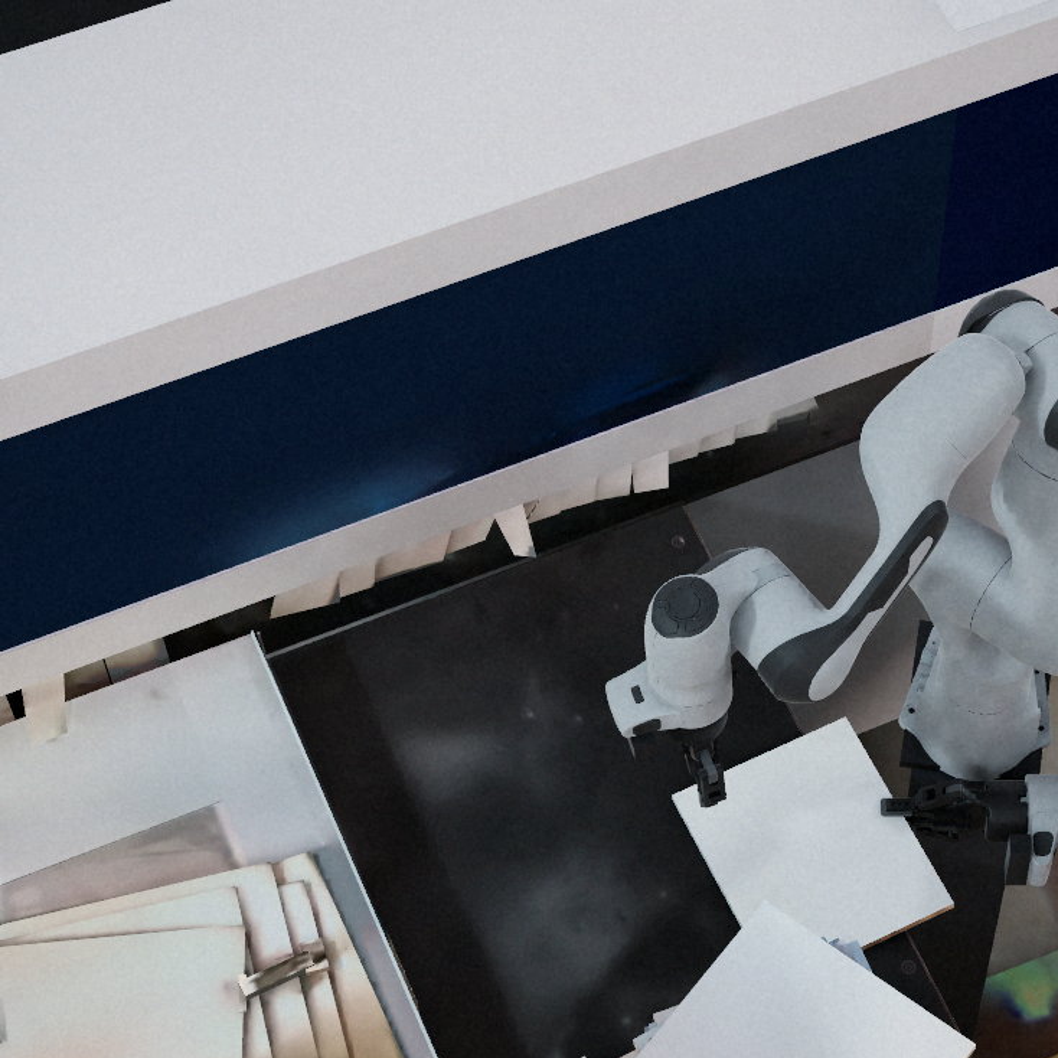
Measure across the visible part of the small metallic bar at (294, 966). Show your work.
True size ≈ 10.6 cm
Edge pixels: (239, 993), (325, 951)
Size in pixels = √((325 − 239)² + (993 − 951)²) = 96 px
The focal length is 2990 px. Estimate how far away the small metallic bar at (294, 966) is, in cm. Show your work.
Distance from the camera = focal length × true size / size in pixels = 2990 × 10.6 / 96 = 330.1 cm
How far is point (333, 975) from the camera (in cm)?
337.2
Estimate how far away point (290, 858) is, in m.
3.448
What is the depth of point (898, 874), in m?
3.549
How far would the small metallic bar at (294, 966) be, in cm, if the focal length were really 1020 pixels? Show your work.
Distance from the camera = focal length × true size / size in pixels = 1020 × 10.6 / 96 = 112.6 cm
